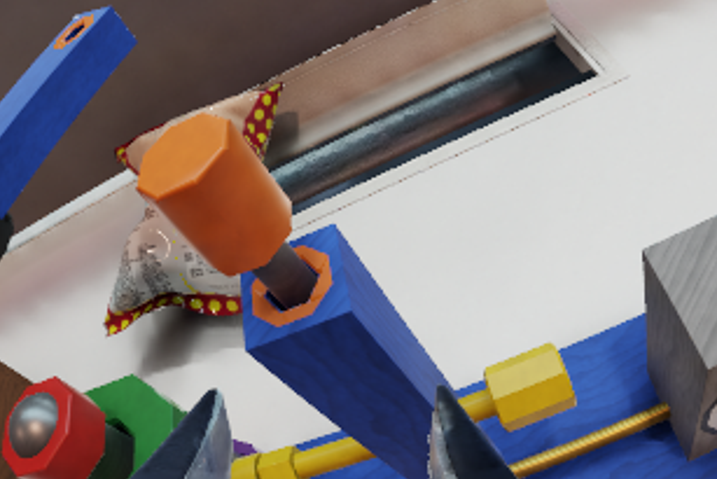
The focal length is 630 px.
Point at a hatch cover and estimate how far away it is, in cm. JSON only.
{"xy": [407, 54], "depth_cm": 49.7}
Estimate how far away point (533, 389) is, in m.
0.19
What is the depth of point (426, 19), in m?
0.48
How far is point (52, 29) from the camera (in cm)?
43.8
